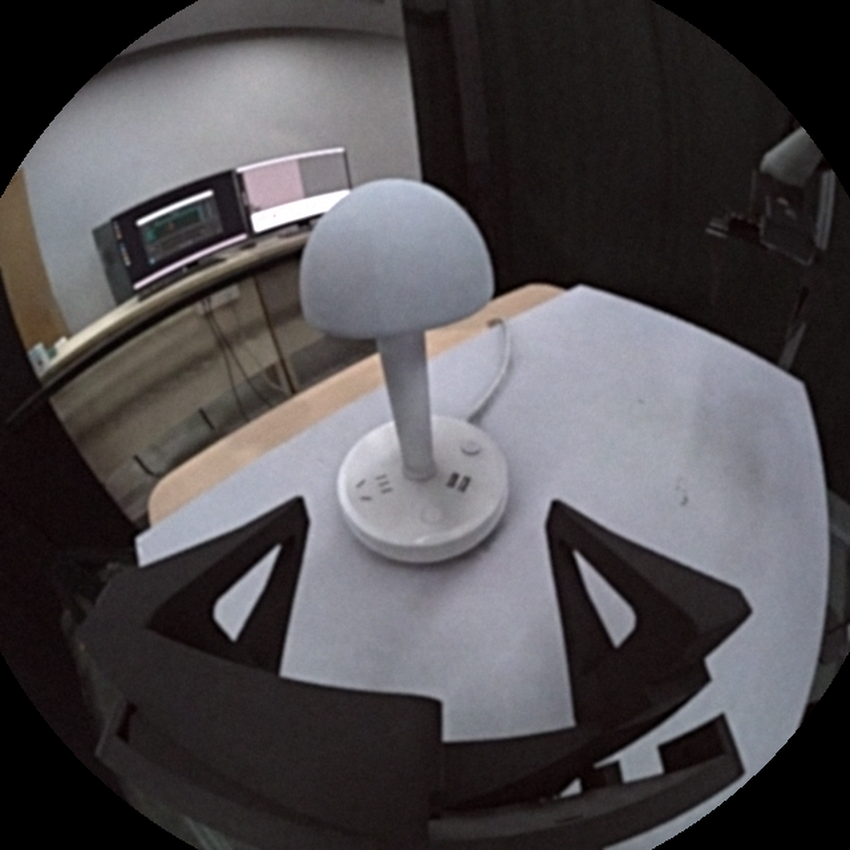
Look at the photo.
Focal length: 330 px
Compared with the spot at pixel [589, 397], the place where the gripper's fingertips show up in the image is lower.
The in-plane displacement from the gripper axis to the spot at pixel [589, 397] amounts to 6.5 in to the right and 1.5 in down.
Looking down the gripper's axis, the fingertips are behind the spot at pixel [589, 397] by 8.2 in.
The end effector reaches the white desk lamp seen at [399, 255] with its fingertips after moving 0.4 in to the left, 3.4 in up and 1.0 in forward.
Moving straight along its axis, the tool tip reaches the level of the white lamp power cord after 9.0 in.
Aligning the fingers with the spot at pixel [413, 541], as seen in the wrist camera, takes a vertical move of 2.4 in down.
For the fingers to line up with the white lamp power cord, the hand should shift 2.7 in to the right.
